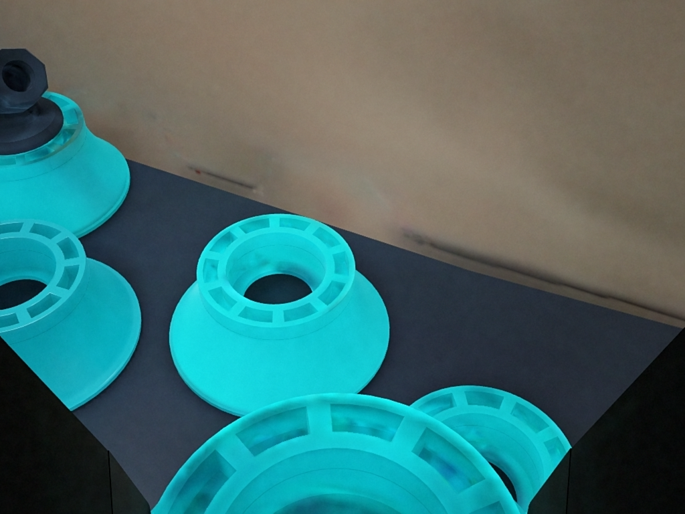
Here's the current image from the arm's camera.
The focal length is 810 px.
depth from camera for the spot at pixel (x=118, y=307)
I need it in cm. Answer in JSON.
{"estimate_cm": 22.7}
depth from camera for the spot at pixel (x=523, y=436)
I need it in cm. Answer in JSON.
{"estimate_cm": 17.9}
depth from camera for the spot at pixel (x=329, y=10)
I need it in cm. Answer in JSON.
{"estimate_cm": 23.1}
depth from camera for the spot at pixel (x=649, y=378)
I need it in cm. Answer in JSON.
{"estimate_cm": 5.7}
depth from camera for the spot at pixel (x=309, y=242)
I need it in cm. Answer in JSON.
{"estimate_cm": 22.2}
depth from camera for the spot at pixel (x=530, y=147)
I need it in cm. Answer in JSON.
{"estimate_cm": 23.1}
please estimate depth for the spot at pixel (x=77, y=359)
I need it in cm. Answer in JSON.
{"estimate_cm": 21.2}
